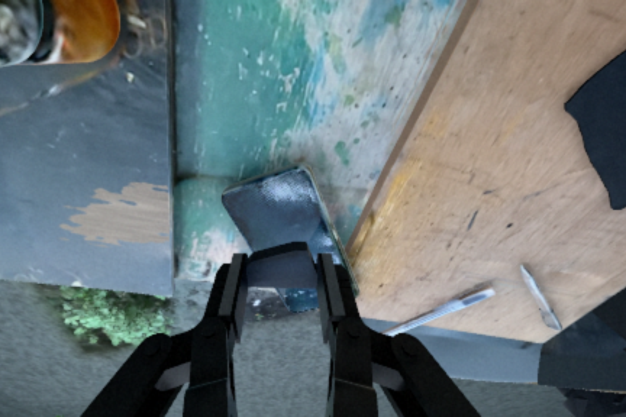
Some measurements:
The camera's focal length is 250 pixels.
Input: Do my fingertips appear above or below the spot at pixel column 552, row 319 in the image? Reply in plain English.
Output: In the image, the fingertips are above the spot at pixel column 552, row 319.
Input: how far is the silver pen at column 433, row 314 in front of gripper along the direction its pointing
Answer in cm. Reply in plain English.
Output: The silver pen at column 433, row 314 lies ahead of the gripper tips, along the gripper axis, by 7.5 cm.
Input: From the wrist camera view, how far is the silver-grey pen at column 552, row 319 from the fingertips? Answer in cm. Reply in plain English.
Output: The silver-grey pen at column 552, row 319 sits 35.1 cm from the gripper's fingertips.
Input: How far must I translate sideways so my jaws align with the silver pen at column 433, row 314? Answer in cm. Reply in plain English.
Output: With respect to the gripper tips, the lateral displacement of the silver pen at column 433, row 314 is 17.0 cm to the right.
